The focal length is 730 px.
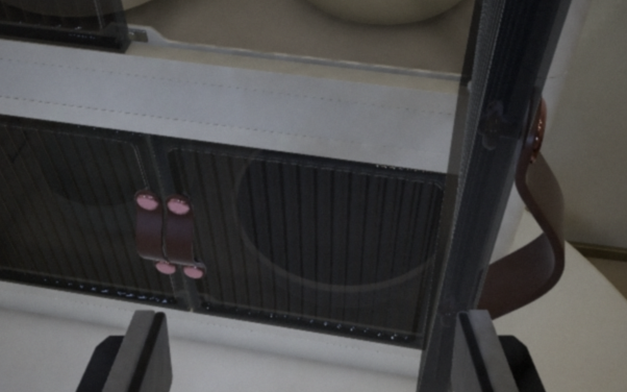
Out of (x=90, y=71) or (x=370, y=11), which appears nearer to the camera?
(x=90, y=71)

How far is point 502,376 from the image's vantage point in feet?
0.487

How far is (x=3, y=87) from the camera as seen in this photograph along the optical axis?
44.6 centimetres

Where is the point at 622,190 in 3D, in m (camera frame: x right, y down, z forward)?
(0.361, -0.007, 0.846)

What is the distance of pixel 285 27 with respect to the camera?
0.491 m

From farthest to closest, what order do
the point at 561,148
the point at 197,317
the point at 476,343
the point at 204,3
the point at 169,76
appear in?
1. the point at 561,148
2. the point at 197,317
3. the point at 204,3
4. the point at 169,76
5. the point at 476,343

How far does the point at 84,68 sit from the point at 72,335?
31.0 centimetres

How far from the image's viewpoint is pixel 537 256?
7.72 inches

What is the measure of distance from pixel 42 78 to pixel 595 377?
492 mm

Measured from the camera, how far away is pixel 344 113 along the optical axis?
0.408 m

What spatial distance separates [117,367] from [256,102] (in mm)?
278

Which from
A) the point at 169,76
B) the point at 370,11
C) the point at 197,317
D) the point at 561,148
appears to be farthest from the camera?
the point at 561,148

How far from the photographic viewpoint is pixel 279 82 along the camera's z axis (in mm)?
401

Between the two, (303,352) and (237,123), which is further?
(303,352)

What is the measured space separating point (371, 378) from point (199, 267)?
181mm

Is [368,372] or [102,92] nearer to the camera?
[102,92]

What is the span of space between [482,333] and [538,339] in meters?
0.511

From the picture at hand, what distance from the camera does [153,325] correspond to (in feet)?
0.543

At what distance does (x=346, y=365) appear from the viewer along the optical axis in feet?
2.043

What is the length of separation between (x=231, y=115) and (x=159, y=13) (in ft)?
0.408

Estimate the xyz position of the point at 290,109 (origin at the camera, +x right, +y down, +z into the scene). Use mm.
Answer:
(-13, -49, 414)

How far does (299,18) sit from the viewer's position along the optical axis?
49.8 centimetres

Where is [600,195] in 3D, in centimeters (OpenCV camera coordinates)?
(34.0, -0.1, 85.8)
